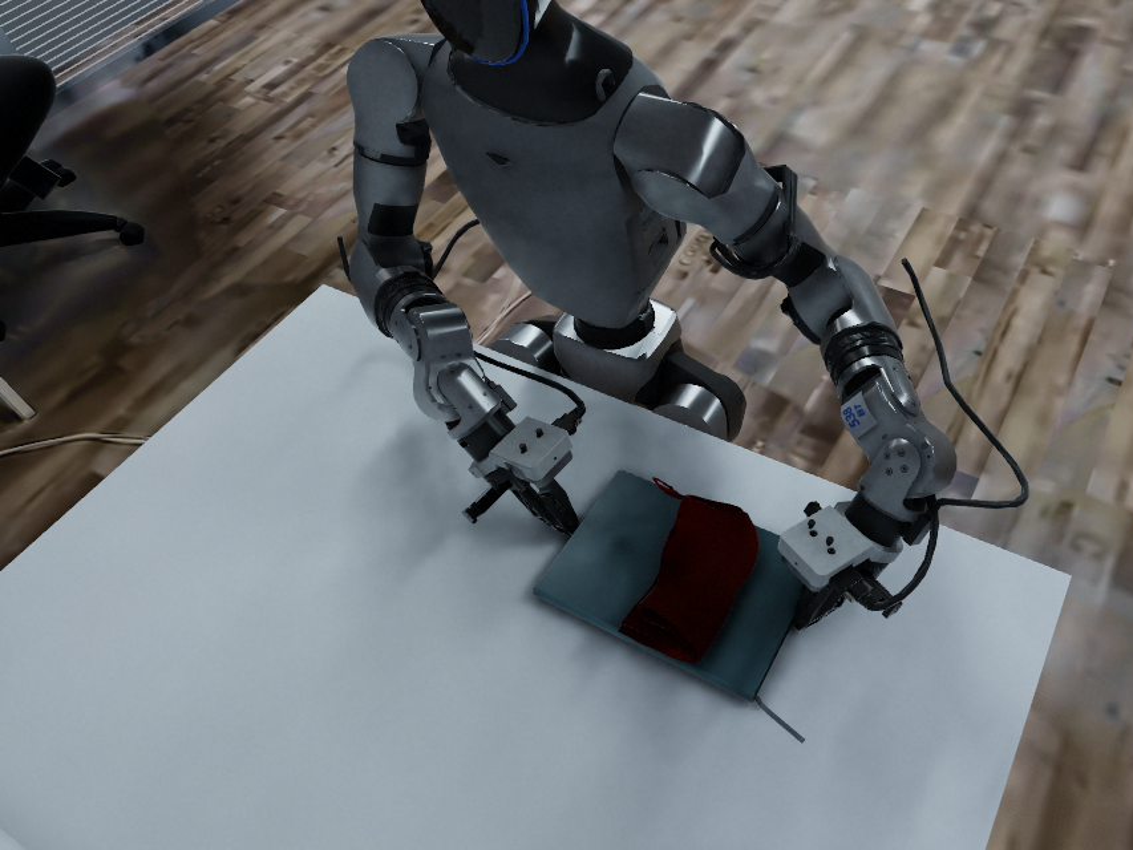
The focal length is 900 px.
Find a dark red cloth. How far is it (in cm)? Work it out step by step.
Position in the image: (715, 558)
Edges: (673, 658), (708, 499)
Size in pixels = √((708 - 673)² + (658 - 499)²) = 163 px
Actual size ≈ 14.0 cm
Distance = focal length · actual size / size in pixels = 900 · 14.0 / 163 = 77.3 cm
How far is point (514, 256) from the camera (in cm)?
89.7
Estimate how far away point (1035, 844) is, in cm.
135.7
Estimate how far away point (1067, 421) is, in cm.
184.5
